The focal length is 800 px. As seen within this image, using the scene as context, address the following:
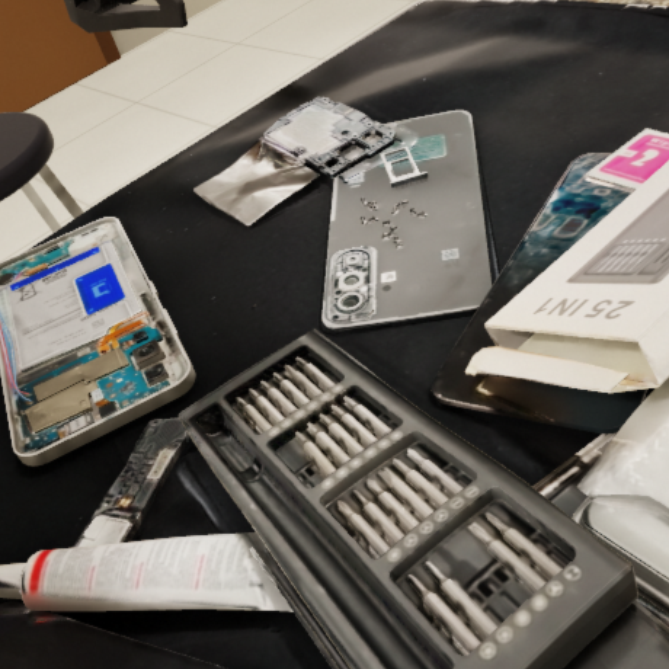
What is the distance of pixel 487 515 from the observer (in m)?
0.215

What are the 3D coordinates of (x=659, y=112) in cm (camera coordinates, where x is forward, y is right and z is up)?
(39.2, 16.0, 10.9)

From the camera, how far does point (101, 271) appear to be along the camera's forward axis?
1.319 feet

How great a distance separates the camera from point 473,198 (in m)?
0.374

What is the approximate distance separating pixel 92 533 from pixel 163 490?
0.029m

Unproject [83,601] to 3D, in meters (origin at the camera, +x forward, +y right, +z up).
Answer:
(0.247, -0.077, -0.082)

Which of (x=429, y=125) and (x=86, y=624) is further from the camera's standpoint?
(x=429, y=125)

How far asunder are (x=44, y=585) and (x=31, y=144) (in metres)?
1.226

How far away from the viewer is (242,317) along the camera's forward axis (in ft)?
1.173

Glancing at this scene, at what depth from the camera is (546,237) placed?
0.333m

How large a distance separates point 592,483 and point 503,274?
117 millimetres

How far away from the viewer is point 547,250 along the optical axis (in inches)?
12.83

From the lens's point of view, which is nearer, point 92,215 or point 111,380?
point 111,380

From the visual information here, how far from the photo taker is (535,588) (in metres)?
0.193

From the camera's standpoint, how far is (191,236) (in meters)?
0.420

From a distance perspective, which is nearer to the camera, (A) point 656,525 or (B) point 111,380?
(A) point 656,525

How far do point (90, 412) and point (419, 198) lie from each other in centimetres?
18.1
